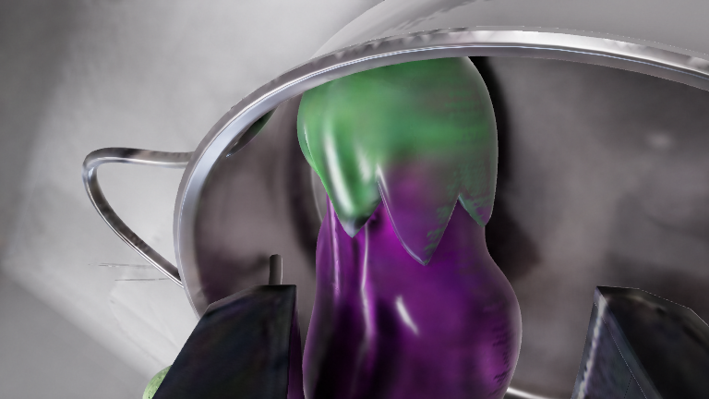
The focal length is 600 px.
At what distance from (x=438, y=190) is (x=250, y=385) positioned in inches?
1.15

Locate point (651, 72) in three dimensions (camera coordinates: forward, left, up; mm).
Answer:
(43, -21, 9)

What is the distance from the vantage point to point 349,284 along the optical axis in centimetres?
7.6

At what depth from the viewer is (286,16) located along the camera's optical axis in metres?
0.087

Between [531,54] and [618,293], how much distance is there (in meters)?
0.047

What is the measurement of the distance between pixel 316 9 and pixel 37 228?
0.116 meters

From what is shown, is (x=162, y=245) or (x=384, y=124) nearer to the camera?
(x=384, y=124)

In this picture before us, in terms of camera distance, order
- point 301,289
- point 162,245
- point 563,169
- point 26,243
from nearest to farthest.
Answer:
point 563,169
point 301,289
point 162,245
point 26,243

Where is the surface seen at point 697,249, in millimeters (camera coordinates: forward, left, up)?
(83, -48, -7)

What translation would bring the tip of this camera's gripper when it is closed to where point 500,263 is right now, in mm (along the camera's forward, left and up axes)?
(11, -12, 10)

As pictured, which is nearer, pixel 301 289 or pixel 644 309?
pixel 644 309

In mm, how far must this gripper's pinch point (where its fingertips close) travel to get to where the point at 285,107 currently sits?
41

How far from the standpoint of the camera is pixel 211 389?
6.3 centimetres

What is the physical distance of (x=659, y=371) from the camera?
67mm

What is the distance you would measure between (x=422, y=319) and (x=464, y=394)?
0.013 meters

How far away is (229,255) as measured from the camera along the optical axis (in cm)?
9.3

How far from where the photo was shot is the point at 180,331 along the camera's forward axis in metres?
0.167

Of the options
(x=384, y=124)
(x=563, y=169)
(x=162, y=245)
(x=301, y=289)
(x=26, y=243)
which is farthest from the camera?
(x=26, y=243)

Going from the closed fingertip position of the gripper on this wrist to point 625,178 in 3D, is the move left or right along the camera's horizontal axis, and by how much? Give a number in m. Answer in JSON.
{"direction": "right", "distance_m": 0.024}

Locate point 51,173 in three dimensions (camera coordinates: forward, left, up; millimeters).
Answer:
(138, 70, 6)

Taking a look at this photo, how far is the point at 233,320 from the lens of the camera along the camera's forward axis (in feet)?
0.243

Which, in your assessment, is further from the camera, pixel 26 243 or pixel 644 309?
pixel 26 243

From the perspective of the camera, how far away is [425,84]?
0.212 ft

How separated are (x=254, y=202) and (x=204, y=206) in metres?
0.018

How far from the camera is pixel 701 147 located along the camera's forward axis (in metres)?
0.074

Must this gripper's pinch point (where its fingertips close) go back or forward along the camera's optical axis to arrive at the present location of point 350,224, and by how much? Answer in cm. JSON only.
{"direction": "back", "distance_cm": 2.0}
